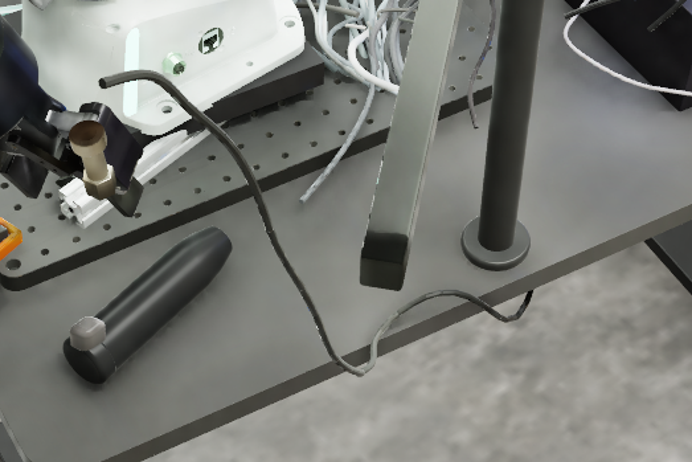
Okay, and how long is the black cylinder?
(A) 33 cm (B) 22 cm (C) 10 cm (D) 15 cm
D
How wide must the gripper open to fit around the black cylinder?
(A) 4 cm (B) 2 cm (C) 1 cm (D) 6 cm
A
Depth to the black cylinder, please.
(A) 30 cm (B) 115 cm (C) 59 cm
B
